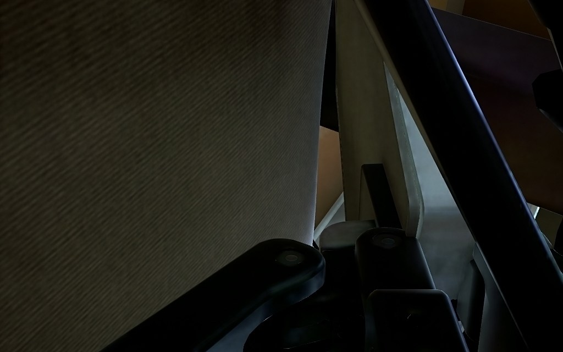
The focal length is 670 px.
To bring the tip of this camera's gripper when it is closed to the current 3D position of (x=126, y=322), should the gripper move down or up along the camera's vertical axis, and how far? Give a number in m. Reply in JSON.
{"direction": "down", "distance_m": 0.065}

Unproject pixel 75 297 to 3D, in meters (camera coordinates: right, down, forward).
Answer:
(-0.087, 0.051, 0.284)

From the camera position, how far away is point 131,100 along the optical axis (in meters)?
0.270

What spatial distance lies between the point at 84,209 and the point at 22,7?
89 mm

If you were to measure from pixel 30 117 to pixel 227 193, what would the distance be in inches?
6.21

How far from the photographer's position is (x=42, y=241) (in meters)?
0.254

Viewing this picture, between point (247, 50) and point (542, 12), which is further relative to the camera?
point (247, 50)

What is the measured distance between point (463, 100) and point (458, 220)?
0.079m

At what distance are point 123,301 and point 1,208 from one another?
0.336 ft

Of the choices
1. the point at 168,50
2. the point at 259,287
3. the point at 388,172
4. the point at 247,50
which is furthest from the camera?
the point at 247,50

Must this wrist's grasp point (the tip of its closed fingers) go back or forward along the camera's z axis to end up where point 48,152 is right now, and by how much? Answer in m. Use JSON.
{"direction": "forward", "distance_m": 0.071}

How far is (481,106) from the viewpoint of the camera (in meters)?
0.451

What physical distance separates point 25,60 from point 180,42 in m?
0.081

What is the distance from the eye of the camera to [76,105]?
244 millimetres

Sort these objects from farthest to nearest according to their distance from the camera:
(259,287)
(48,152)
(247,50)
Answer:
(247,50)
(48,152)
(259,287)

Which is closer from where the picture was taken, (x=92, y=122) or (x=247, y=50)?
(x=92, y=122)

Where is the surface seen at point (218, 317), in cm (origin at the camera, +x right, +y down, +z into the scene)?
(-0.9, 2.1, 10.1)

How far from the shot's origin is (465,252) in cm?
12.7

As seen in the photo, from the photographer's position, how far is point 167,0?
0.879 feet

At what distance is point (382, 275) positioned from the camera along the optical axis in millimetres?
112

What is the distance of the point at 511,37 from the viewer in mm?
460

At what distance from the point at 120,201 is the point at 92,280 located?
0.037 metres

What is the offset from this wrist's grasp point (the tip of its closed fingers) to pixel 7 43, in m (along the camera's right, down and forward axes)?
(-0.116, -0.047, 0.039)

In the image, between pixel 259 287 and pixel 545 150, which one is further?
pixel 545 150

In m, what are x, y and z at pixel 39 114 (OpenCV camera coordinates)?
(-0.083, -0.021, 0.230)

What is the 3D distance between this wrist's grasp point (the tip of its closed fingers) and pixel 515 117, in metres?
0.303

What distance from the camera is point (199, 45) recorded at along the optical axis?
29.8cm
